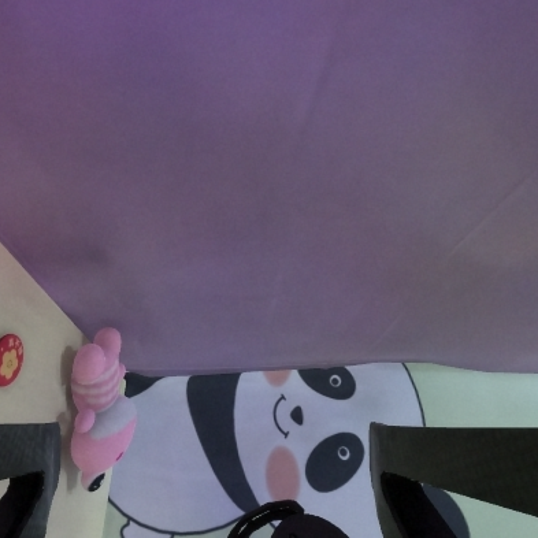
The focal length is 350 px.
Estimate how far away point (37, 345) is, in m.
0.41
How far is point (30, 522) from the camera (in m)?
0.07
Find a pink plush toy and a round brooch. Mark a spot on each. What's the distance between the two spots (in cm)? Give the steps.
Pink plush toy: pixel (97, 401), depth ~ 49.1 cm
Round brooch: pixel (8, 344), depth ~ 34.3 cm
Offset across the image ~ 11.9 cm
Depth offset = 49.1 - 34.3 = 14.8 cm
Straight-line distance = sqrt(offset across the image**2 + depth offset**2) = sqrt(11.9**2 + 14.8**2) = 19.0 cm
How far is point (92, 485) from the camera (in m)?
0.49
